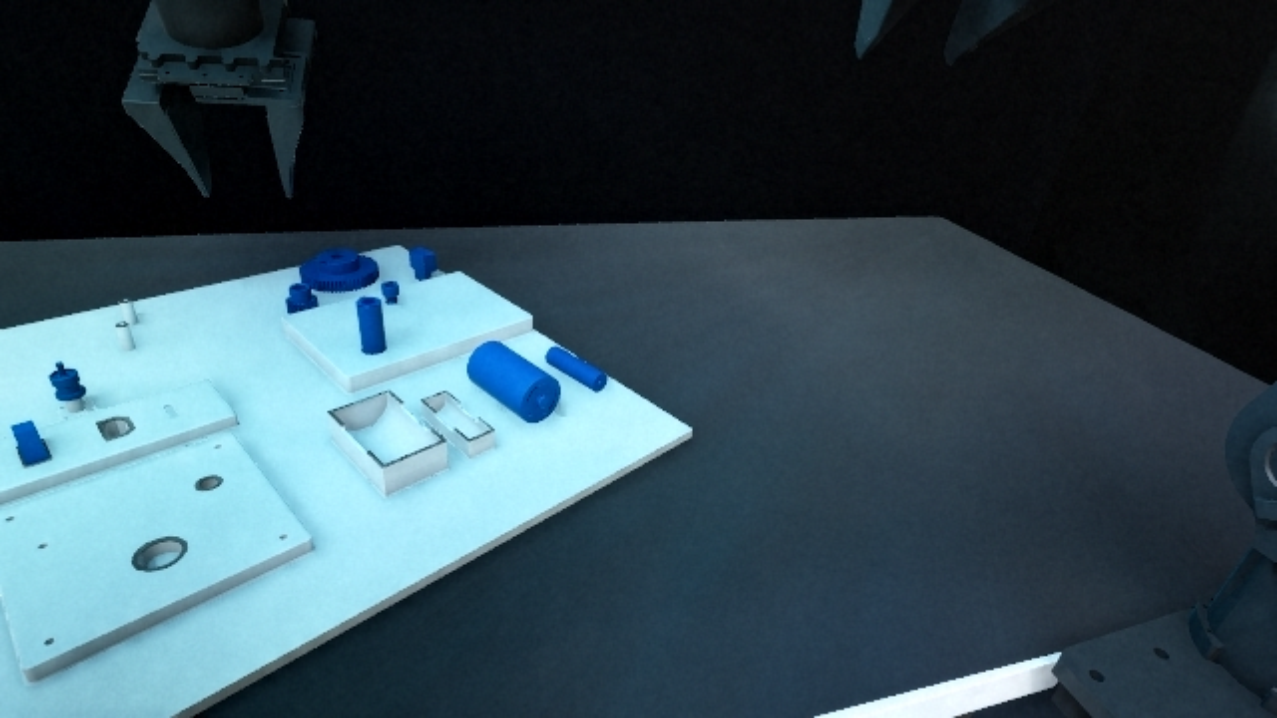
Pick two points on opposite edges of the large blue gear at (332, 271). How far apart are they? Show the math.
True span ≈ 6.3 cm
Edges: (299, 271), (378, 271)
Span in pixels = 378 − 299 = 79 px
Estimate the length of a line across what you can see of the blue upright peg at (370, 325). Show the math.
True span ≈ 3.9 cm
Edges: (367, 297), (375, 354)
Span in pixels = √((375 − 367)² + (354 − 297)²) = 58 px
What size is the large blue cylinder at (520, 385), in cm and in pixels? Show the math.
True span ≈ 6.6 cm
Edges: (473, 351), (554, 410)
Span in pixels = √((554 − 473)² + (410 − 351)²) = 100 px
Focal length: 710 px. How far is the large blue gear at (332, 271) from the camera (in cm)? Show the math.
Depth = focal length × true span ÷ span in pixels = 710 × 6.3 ÷ 79 = 56.6 cm
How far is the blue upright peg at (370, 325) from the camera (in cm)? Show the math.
Depth = focal length × true span ÷ span in pixels = 710 × 3.9 ÷ 58 = 47.7 cm
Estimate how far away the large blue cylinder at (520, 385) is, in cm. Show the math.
Depth = focal length × true span ÷ span in pixels = 710 × 6.6 ÷ 100 = 46.9 cm
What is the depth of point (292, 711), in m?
0.280
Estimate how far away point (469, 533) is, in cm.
36.2
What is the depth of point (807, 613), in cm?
34.4
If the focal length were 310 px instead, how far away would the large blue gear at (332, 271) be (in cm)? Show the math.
Depth = focal length × true span ÷ span in pixels = 310 × 6.3 ÷ 79 = 24.7 cm
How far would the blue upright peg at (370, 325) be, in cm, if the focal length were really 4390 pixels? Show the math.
Depth = focal length × true span ÷ span in pixels = 4390 × 3.9 ÷ 58 = 295.2 cm
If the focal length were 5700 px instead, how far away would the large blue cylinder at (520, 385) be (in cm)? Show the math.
Depth = focal length × true span ÷ span in pixels = 5700 × 6.6 ÷ 100 = 376.2 cm
